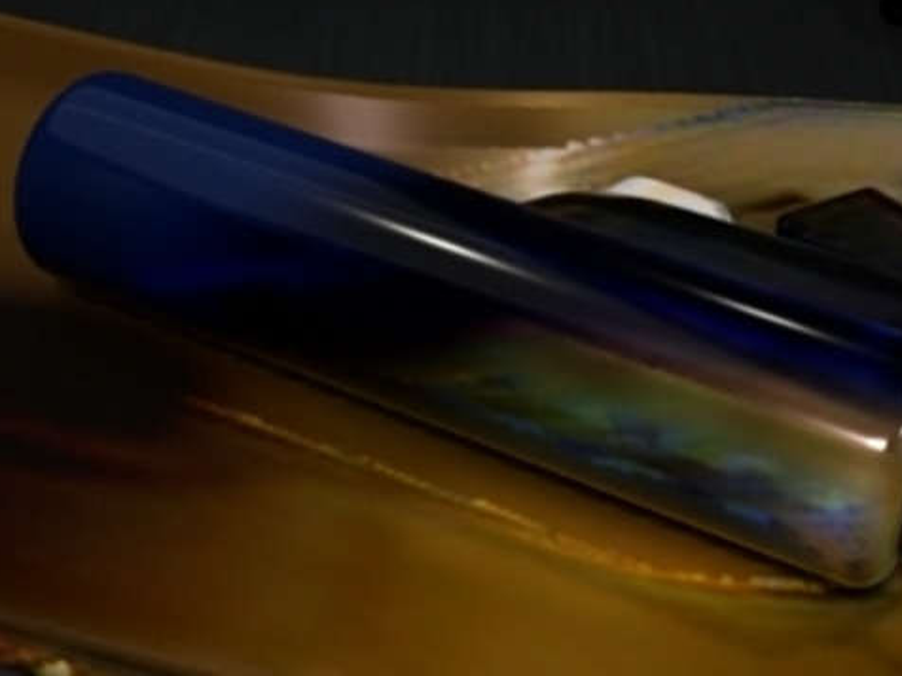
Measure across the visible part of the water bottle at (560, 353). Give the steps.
Actual size ≈ 8.7 cm
Endpoints: (525, 460), (601, 231)
Size in pixels = √((601 - 525)² + (460 - 231)²) = 241 px
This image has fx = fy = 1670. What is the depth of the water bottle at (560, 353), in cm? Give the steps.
Depth = focal length · actual size / size in pixels = 1670 · 8.7 / 241 = 60.3 cm
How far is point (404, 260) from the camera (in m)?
0.598
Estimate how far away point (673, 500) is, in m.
0.577
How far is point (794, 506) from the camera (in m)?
0.551
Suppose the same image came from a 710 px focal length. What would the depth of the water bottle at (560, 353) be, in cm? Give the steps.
Depth = focal length · actual size / size in pixels = 710 · 8.7 / 241 = 25.6 cm
